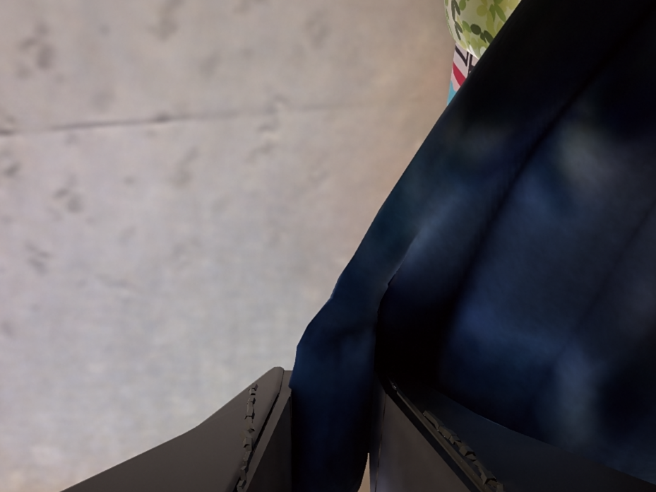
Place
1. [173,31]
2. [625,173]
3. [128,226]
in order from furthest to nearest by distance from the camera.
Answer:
[128,226] → [173,31] → [625,173]

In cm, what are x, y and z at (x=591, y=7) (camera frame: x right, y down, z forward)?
(2.1, -1.9, 6.4)

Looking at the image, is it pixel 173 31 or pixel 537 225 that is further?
pixel 173 31

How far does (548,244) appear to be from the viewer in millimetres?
68

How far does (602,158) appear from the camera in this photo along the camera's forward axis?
0.064 meters

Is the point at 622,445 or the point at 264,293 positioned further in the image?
the point at 264,293

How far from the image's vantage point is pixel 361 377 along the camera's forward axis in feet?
0.282

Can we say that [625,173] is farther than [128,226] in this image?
No

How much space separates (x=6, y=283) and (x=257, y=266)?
49.0 cm

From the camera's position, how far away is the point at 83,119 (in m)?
1.403

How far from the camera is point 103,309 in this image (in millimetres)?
1653

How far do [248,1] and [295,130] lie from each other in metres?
0.256

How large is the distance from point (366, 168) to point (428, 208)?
1.509m

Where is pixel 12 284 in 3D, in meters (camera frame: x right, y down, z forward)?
(-0.615, 0.075, 1.574)

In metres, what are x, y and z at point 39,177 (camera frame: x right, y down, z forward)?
(-0.517, -0.122, 1.451)

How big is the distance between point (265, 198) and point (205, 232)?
135mm

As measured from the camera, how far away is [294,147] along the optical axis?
4.976 ft

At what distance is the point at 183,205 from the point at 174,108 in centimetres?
20.3

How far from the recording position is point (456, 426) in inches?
2.47

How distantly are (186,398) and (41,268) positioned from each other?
475mm

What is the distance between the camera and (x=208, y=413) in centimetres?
189.2

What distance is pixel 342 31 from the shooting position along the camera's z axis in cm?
140.0

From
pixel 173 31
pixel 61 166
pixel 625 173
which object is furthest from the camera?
pixel 61 166
